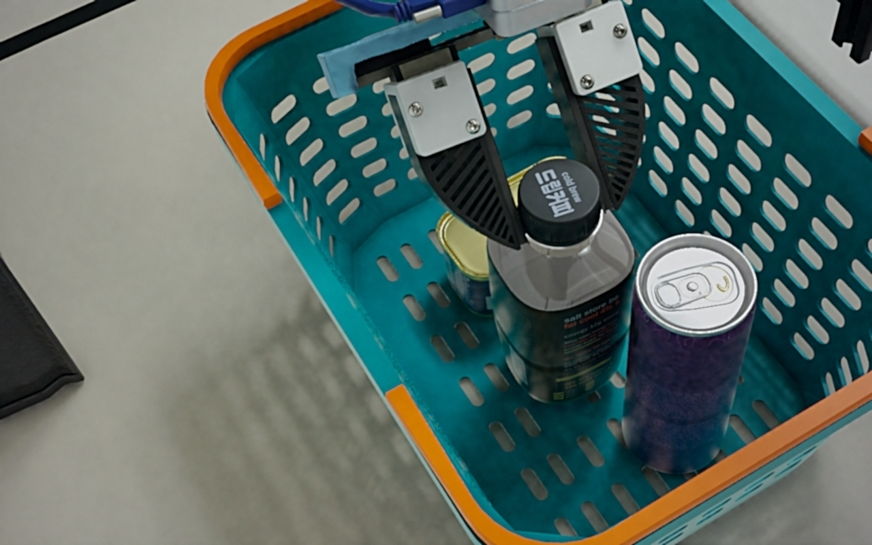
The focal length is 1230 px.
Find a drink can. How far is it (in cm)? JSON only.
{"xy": [697, 285], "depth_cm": 56.2}
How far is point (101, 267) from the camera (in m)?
0.79
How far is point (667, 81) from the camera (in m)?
0.70
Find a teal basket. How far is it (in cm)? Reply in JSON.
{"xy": [248, 73], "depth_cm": 65.4}
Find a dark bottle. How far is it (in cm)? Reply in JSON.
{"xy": [548, 340], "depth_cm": 61.5}
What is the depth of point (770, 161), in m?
0.65
